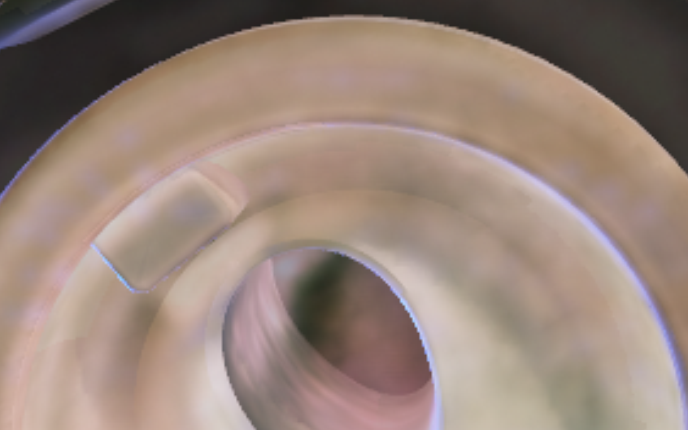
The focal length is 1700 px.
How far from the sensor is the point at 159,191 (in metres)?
0.079

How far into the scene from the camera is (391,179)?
8.4 cm

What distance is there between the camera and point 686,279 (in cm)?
7.6

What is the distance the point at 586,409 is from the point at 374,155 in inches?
0.67

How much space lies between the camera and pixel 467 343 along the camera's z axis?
84 mm

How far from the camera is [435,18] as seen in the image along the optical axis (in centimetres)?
9.3

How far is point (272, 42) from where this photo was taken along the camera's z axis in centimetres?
7.7

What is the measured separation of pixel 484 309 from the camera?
0.275 ft

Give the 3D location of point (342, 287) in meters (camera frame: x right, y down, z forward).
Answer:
(0.000, 0.004, 0.106)

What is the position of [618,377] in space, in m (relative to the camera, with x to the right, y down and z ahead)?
(0.014, 0.008, 0.085)

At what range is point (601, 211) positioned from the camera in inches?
3.00

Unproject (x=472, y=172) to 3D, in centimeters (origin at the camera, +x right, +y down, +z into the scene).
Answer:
(0.6, -0.2, 8.3)

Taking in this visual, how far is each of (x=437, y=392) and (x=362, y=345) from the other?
2.2 centimetres

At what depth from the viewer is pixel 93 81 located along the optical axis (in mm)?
95

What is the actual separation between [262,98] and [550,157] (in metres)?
0.013
